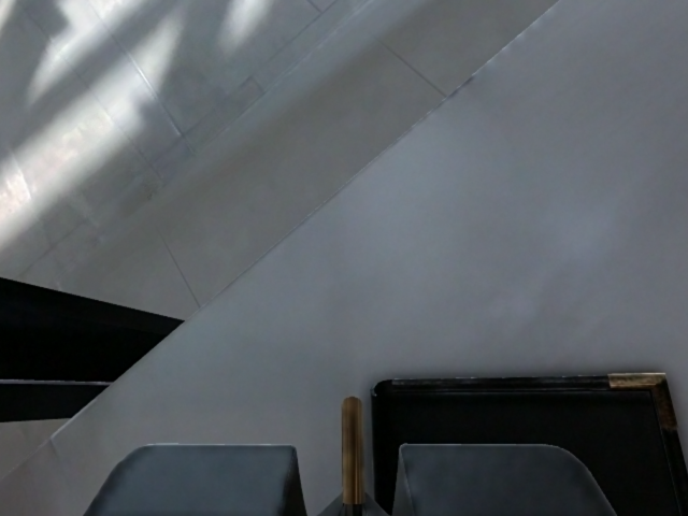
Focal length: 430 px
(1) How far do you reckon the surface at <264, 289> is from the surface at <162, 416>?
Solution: About 11.8 cm apart.
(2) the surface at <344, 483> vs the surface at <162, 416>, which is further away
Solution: The surface at <162, 416>, it's more distant.
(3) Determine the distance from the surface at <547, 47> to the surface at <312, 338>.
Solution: Estimated: 25.6 cm.
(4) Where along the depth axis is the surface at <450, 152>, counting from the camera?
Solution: The surface at <450, 152> sits about 29.7 cm away.
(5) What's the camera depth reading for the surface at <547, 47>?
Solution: I'd estimate 29.5 cm.
